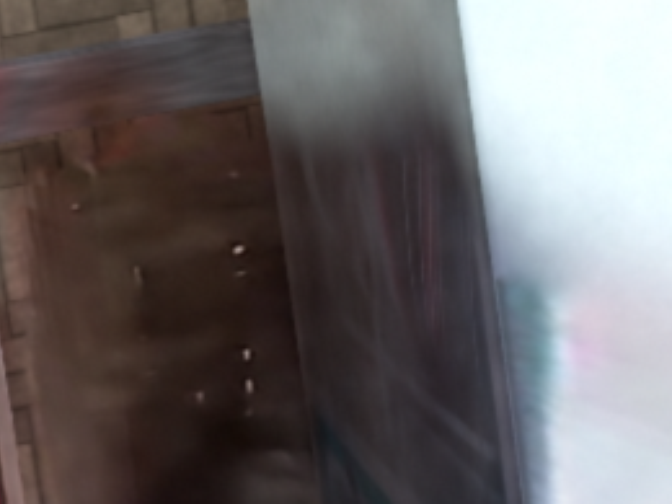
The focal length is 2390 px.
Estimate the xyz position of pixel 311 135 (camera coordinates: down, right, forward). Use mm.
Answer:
(-77, -16, 1589)

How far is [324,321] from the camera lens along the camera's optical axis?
165.9 cm

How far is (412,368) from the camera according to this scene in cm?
145.6

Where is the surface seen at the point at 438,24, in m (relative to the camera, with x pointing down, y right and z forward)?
(-0.120, 0.054, 1.265)

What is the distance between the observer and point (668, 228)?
1.286 meters

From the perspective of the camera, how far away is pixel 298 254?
1.696 m

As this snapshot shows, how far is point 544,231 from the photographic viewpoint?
126.8 cm

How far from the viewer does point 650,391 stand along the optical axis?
1.302 metres

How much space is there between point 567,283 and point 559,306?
13 mm

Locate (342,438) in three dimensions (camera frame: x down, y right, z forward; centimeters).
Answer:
(13.0, 0.4, 167.3)

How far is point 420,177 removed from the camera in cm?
135.7

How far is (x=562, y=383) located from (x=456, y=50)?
190 mm

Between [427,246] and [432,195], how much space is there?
1.67 inches

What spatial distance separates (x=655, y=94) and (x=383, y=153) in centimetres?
20.9

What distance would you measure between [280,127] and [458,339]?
370 mm

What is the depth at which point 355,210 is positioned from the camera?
1515mm

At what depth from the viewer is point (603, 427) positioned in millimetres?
1299
